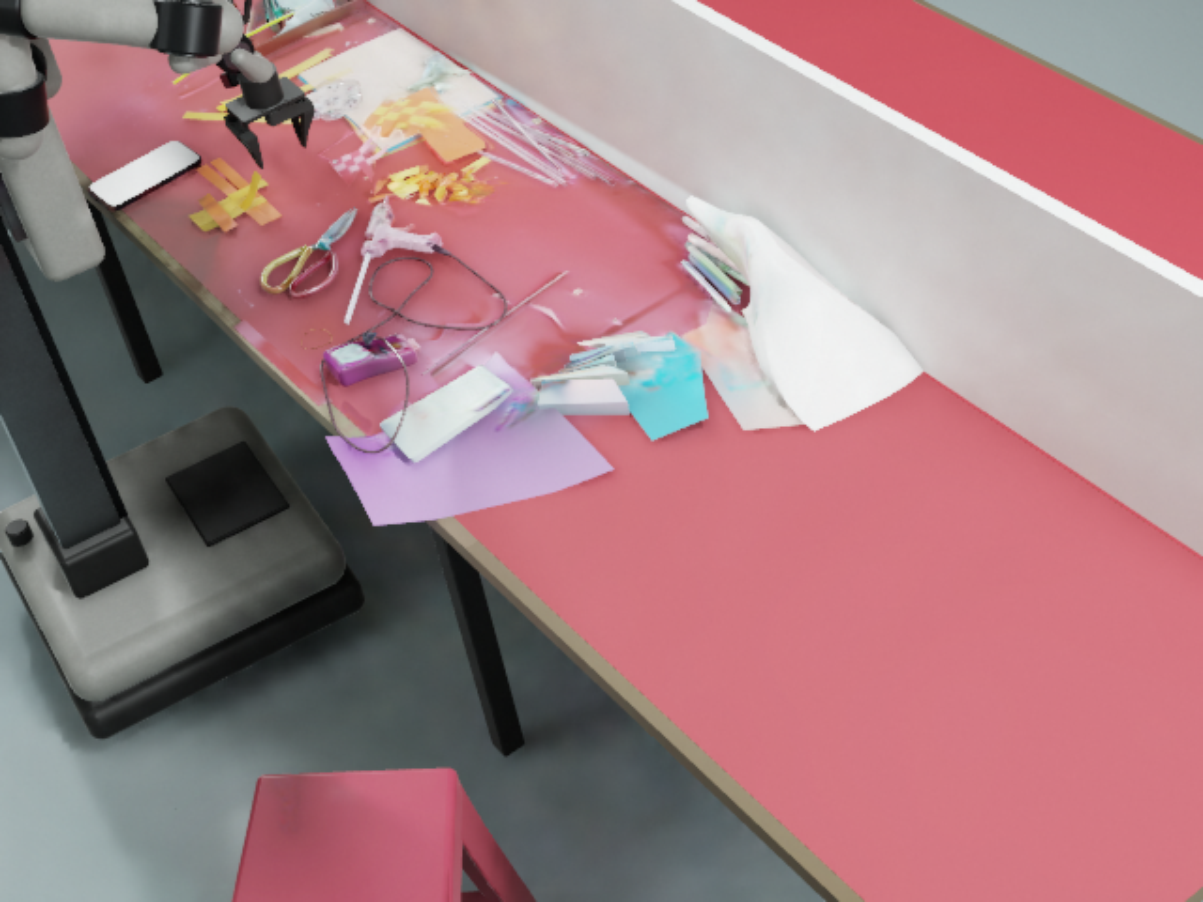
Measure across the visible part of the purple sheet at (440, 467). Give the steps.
True size ≈ 27.5 cm
Endpoints: (363, 506), (555, 409)
Size in the image = sqrt((555 - 363)^2 + (506 - 409)^2) = 215 px
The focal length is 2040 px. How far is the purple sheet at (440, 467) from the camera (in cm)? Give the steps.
Distance = focal length * true size / size in the image = 2040 * 27.5 / 215 = 260.9 cm
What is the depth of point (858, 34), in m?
3.157
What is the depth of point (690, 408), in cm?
256.7
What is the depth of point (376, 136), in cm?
313.8
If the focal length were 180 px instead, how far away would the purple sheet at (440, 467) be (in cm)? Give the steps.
Distance = focal length * true size / size in the image = 180 * 27.5 / 215 = 23.0 cm
